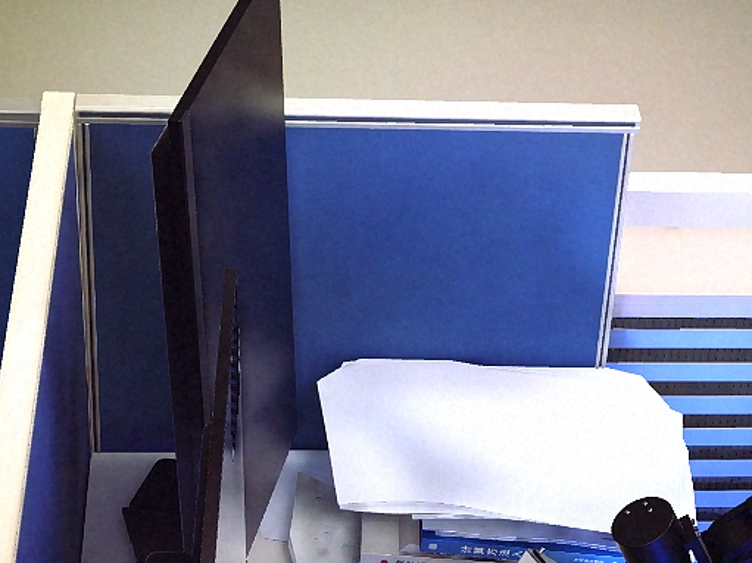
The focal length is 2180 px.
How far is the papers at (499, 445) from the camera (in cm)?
239.7
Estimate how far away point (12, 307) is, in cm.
196.0
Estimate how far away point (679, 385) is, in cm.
261.8
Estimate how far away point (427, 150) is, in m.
2.339
